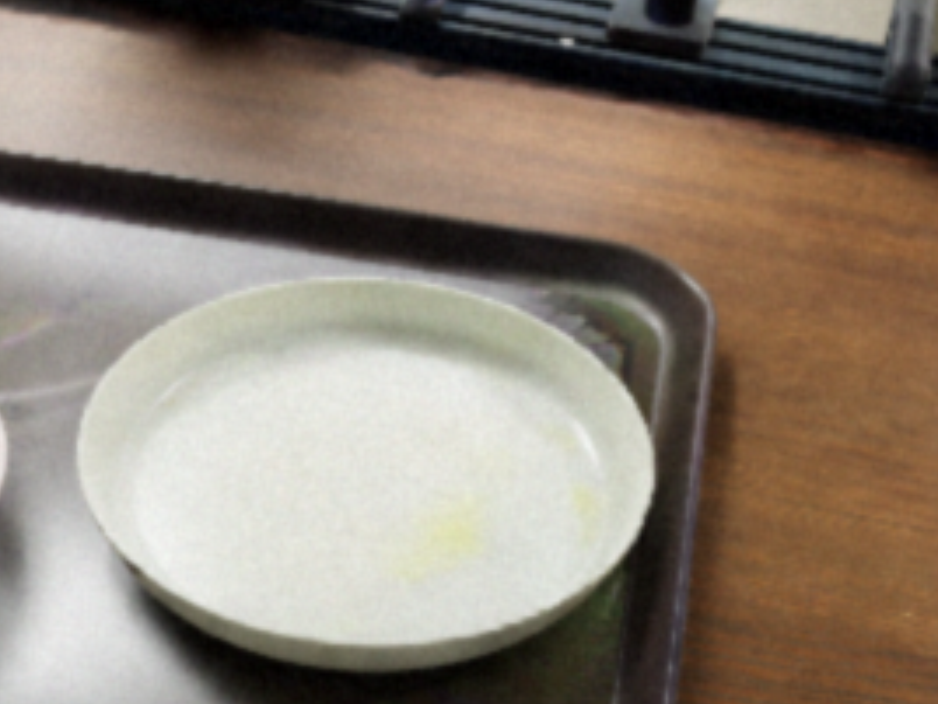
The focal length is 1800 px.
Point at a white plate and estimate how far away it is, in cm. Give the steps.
Position in the image: (372, 499)
Edges: (81, 474), (654, 474)
Size in the image = 654 - 81 = 573 px
Actual size ≈ 18.4 cm
Depth = focal length × actual size / size in the image = 1800 × 18.4 / 573 = 57.8 cm
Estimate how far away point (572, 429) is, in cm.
62.3
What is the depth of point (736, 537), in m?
0.598
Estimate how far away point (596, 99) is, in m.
0.812
